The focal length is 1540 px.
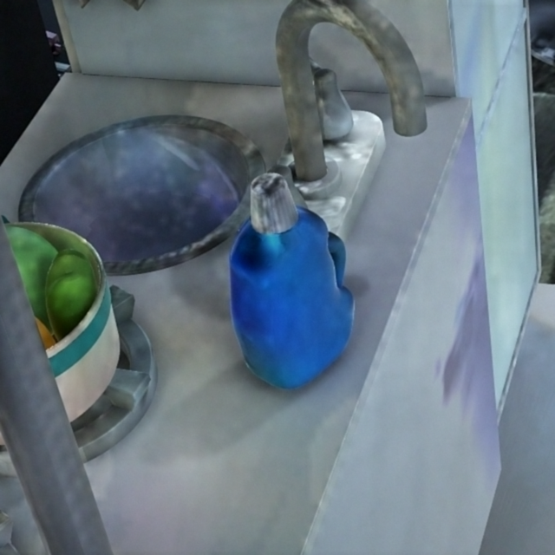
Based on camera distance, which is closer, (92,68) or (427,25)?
(427,25)

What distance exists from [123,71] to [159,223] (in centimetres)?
12.2

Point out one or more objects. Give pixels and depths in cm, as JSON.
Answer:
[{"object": "blue detergent bottle", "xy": [284, 318], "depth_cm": 81.7}]

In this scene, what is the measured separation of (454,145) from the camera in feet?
3.305

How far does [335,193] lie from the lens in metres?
0.958

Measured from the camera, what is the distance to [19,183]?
41.10 inches

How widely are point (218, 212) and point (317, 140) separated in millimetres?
143

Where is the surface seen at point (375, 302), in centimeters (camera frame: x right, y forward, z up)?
(5.8, 90.3, -1.5)

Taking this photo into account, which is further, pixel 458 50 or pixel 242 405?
pixel 458 50

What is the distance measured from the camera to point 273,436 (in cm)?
83.5

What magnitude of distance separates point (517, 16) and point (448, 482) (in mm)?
396

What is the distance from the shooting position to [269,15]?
1046 mm

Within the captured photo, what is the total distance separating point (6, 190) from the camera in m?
1.040

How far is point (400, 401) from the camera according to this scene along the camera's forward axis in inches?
36.96

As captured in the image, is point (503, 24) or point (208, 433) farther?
point (503, 24)

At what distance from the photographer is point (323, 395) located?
33.57 inches

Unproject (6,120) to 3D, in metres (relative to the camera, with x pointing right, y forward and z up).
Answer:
(-0.285, 1.617, 0.165)

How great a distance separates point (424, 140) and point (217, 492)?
315 millimetres
